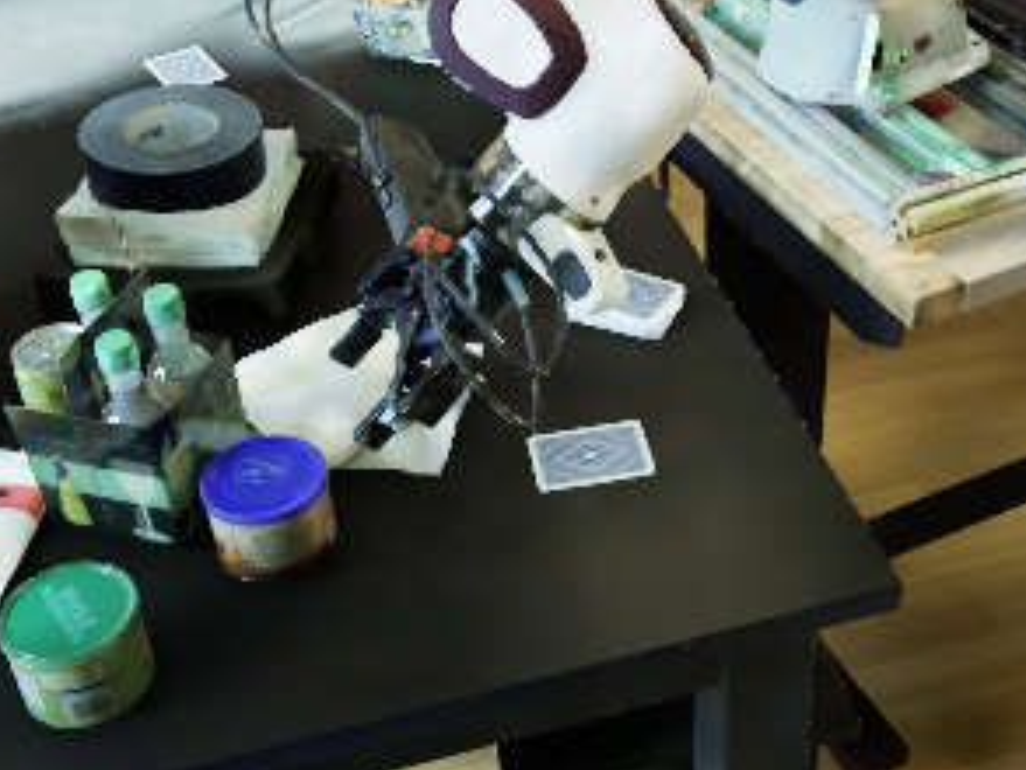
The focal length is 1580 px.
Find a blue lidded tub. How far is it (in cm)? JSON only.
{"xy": [292, 540], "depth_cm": 108.7}
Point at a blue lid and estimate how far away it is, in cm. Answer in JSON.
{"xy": [246, 474], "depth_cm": 110.2}
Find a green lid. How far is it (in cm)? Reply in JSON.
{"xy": [68, 596], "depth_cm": 101.2}
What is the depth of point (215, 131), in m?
1.37
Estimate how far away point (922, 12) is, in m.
1.44
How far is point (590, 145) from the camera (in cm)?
98.7
